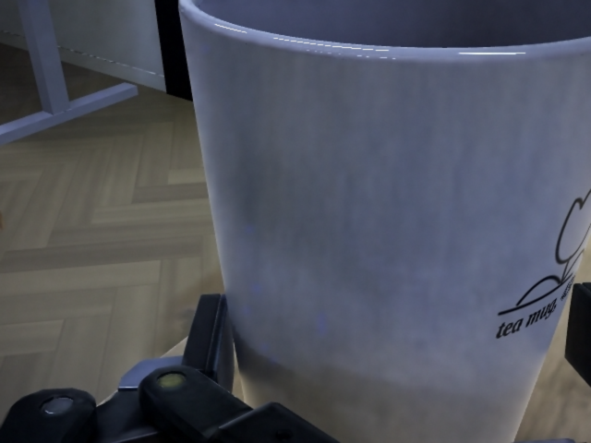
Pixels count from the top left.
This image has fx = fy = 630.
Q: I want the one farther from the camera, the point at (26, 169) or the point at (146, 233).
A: The point at (26, 169) is further away.
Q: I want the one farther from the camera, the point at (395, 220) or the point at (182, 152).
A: The point at (182, 152) is further away.
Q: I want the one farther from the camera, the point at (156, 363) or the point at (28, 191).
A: The point at (28, 191) is further away.
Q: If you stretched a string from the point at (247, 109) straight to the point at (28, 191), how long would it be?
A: Around 5.9 feet.
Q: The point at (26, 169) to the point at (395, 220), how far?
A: About 6.4 feet.
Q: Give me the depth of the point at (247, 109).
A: It's roughly 0.3 feet from the lens.
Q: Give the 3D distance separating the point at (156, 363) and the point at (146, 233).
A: Around 4.8 feet, point to point.
